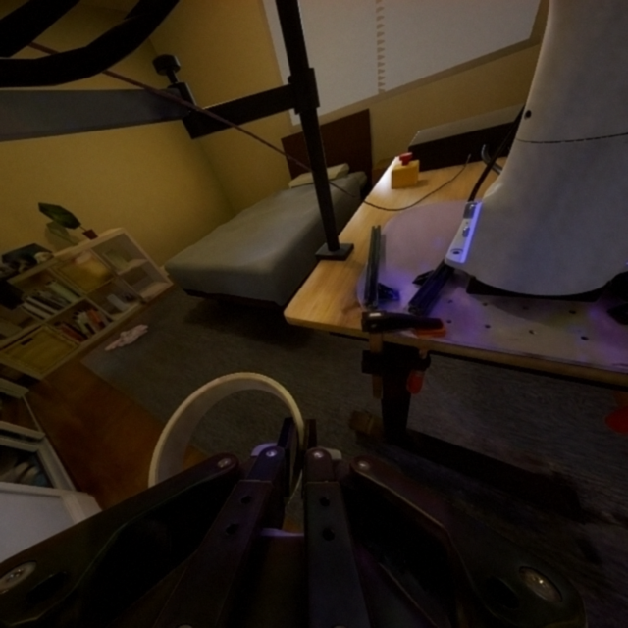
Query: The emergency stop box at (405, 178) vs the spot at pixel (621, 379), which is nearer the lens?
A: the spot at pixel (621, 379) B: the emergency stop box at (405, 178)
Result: A: the spot at pixel (621, 379)
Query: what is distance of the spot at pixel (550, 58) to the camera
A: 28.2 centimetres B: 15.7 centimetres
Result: B: 15.7 centimetres
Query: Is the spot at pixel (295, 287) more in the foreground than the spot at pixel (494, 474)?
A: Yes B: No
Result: B: No
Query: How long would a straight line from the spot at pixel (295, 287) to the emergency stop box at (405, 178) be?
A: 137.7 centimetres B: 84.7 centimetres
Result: B: 84.7 centimetres
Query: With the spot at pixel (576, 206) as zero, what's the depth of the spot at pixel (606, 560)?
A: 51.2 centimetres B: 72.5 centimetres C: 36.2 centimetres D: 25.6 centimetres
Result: C: 36.2 centimetres
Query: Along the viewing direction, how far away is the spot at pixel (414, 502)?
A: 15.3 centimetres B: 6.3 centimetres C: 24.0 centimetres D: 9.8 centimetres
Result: B: 6.3 centimetres
